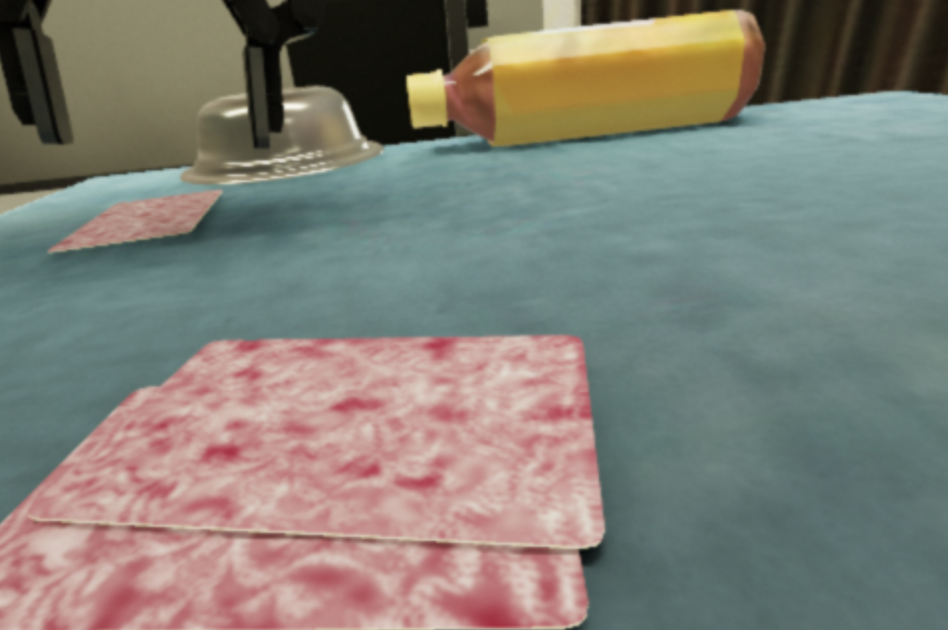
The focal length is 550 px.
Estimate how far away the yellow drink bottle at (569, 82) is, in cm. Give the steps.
Real size: about 18.4 cm
Edges: (446, 97), (763, 61)
Apparent size = sqrt((763 - 446)^2 + (97 - 61)^2) = 319 px
Depth = focal length * real size / apparent size = 550 * 18.4 / 319 = 31.7 cm
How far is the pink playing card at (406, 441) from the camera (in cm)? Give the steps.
Real size: about 8.6 cm
Edges: (99, 441), (594, 441)
Apparent size = 594 - 99 = 495 px
Depth = focal length * real size / apparent size = 550 * 8.6 / 495 = 9.6 cm
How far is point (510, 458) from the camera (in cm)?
8.5
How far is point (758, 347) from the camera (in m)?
0.112
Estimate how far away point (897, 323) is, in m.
0.115
